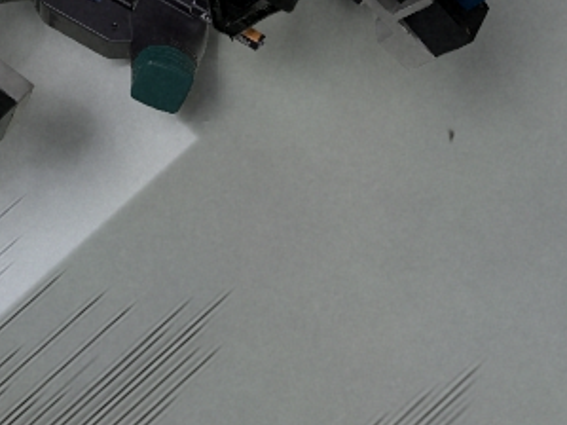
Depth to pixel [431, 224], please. 744 mm
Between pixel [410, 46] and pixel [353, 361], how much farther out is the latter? 166 mm
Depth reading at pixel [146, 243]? 738 mm
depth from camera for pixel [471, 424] 746 mm
